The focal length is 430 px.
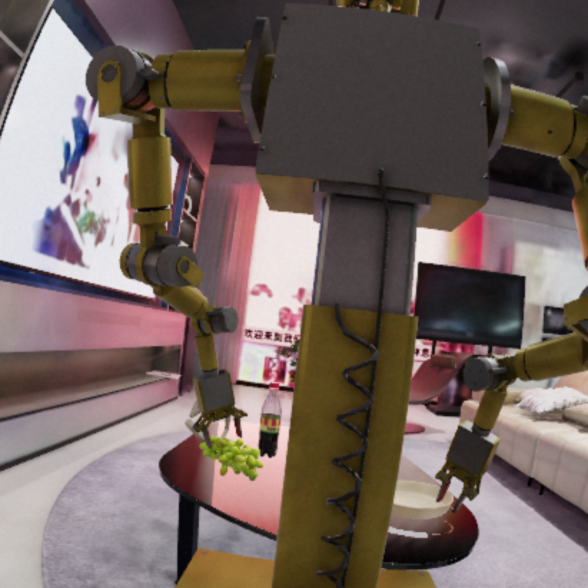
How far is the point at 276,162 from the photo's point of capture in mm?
508

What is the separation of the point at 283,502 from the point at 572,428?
238.8 cm

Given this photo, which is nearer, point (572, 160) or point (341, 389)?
point (341, 389)

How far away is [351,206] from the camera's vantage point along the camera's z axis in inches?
20.42

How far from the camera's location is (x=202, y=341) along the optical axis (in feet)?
3.42

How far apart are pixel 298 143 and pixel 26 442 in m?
1.93

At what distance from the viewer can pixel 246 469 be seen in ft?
3.30

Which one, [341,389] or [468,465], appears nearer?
[341,389]

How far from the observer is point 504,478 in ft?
7.29

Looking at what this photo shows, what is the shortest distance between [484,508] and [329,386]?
71.03 inches

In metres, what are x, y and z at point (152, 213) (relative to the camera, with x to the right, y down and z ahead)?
(-0.250, -0.142, 0.714)

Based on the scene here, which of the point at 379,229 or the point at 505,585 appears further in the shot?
the point at 505,585

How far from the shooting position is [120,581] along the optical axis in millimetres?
943

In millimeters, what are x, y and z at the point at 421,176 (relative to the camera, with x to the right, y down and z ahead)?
(157, -146, 496)

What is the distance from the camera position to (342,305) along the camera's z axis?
50.7 centimetres

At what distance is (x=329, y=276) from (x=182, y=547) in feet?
3.08

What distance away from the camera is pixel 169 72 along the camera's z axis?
0.57 metres
